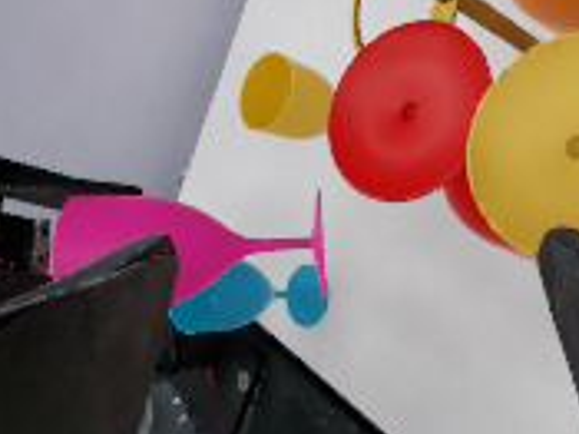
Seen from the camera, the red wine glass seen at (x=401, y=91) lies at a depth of 23.3 centimeters.
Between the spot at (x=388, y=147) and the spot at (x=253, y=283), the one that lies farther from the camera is the spot at (x=253, y=283).
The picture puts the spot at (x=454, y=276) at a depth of 58.7 centimeters.
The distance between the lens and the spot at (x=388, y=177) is 22.8 centimeters.
